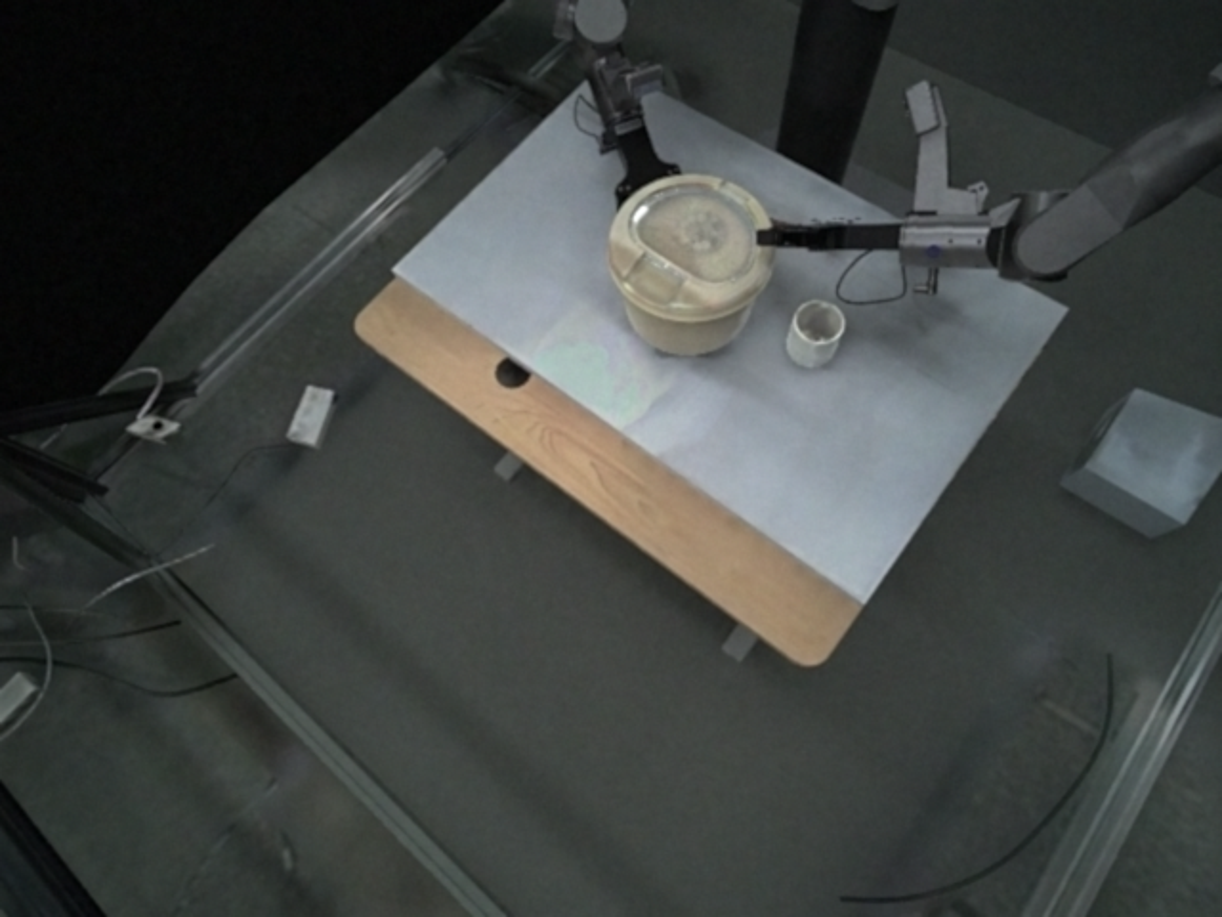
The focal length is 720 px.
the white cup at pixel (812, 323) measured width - 61 mm
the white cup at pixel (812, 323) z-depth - 959 mm
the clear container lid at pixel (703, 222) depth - 868 mm
